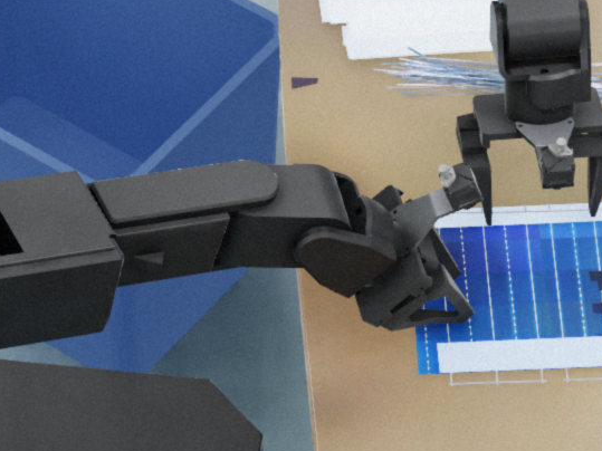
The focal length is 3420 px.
Of the surface at (244, 240) and the surface at (194, 397), the one nearer the lens is the surface at (244, 240).
The blue solar cell panel at (591, 277) sits 2.78 m from the camera.
From where the picture was taken, the surface at (493, 280) is about 2.78 m away.
Straight-line distance, the surface at (524, 69) to the blue solar cell panel at (591, 277): 0.19 m.
